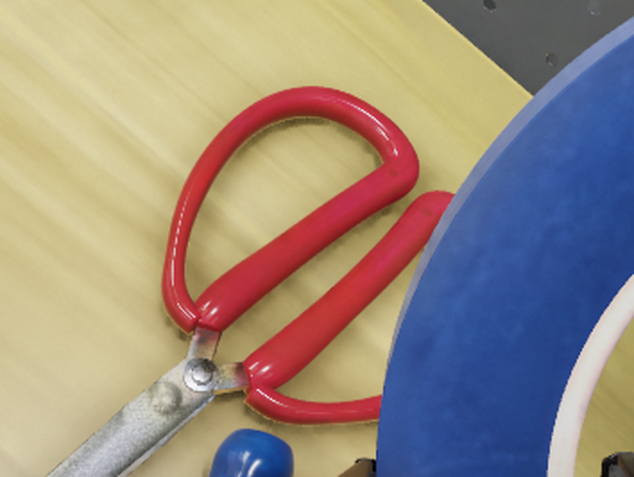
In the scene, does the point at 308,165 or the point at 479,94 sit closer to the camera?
the point at 308,165

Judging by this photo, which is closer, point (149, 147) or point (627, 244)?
point (627, 244)

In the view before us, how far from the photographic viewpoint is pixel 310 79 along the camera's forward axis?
0.314 metres

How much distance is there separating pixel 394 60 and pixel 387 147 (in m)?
0.038

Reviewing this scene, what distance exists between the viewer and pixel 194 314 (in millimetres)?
262

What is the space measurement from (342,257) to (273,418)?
0.052m

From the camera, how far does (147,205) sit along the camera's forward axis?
28.2 centimetres

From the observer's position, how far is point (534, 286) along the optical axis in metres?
0.112

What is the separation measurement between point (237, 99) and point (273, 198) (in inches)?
1.22

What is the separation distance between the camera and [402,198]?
299mm

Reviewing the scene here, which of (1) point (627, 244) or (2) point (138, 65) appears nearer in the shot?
(1) point (627, 244)

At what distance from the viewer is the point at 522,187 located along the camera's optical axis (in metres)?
0.109

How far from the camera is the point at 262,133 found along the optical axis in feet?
0.989

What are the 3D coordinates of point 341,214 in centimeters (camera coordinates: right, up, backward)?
(0.6, 0.6, -28.5)

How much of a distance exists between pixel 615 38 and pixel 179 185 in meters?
0.191

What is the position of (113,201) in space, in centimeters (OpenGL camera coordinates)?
(-5.1, 0.9, -28.0)

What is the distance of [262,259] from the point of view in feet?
0.894
